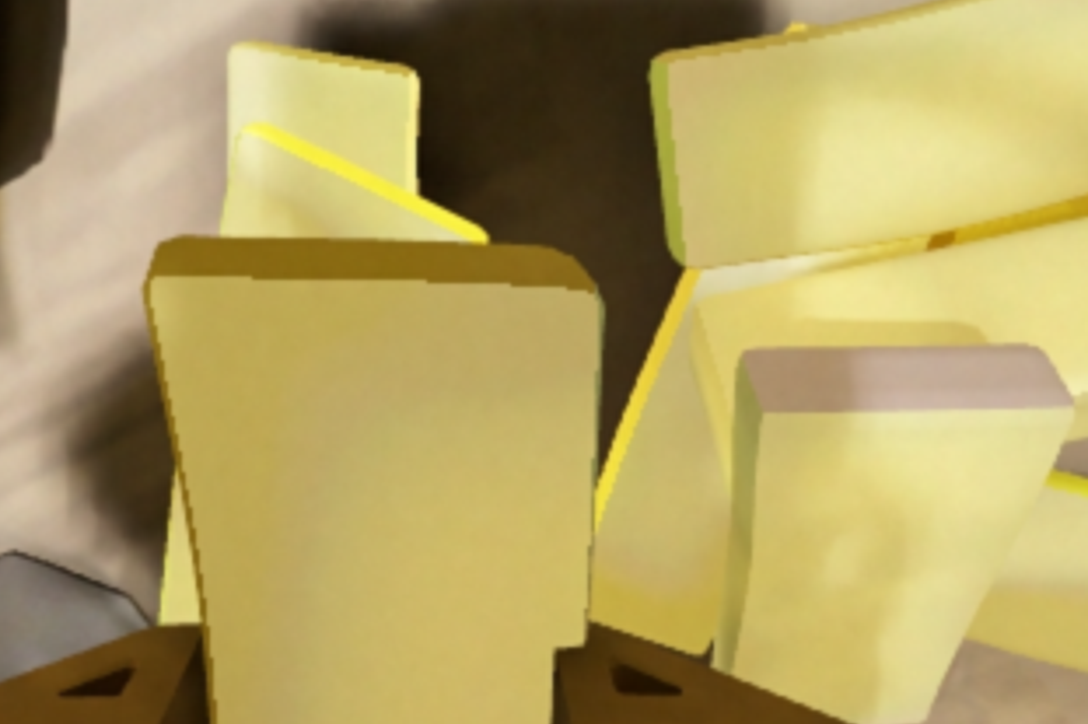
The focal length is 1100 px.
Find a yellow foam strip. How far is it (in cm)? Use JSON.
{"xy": [858, 473], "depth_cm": 11.1}
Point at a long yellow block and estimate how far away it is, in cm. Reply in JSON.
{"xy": [390, 561], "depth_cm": 8.1}
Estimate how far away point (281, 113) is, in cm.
13.5
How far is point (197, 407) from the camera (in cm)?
7.6
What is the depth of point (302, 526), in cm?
8.0
